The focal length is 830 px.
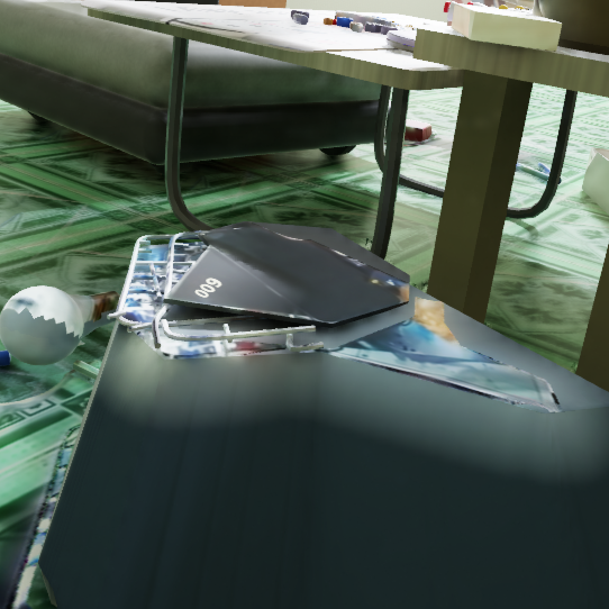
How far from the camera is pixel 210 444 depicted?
428 mm

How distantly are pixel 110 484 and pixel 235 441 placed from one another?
6.4 centimetres

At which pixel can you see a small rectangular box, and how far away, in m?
(508, 26), 0.540 m

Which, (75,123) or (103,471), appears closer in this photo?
(103,471)

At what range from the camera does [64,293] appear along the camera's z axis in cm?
61.3

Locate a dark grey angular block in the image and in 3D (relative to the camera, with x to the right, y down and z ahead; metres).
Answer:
(472, 569), at (0.081, 0.128, 0.402)

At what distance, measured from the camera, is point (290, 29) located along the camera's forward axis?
2.574 feet

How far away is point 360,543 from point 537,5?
41.0 cm

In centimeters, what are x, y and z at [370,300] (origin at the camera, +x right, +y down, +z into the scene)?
(4.2, -0.3, 53.2)

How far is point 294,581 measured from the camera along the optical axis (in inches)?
16.24

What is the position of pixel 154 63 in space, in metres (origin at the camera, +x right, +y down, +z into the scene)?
(-0.181, -0.292, 1.004)

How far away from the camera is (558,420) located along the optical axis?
16.90 inches

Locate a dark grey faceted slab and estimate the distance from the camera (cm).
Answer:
[314,267], 56.7 cm

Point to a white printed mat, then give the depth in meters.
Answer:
(242, 23), 0.786 meters

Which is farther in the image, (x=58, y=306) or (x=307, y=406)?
(x=58, y=306)

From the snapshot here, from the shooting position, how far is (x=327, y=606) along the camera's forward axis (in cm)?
40.7

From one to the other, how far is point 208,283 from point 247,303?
1.29 inches

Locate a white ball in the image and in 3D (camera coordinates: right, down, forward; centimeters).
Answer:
(57,315), at (-17.3, 0.7, 59.5)

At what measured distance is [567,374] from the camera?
1.548 ft

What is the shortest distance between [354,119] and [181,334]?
85.5 cm

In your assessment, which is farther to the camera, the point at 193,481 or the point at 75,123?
the point at 75,123

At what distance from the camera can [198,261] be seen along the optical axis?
54.0 centimetres
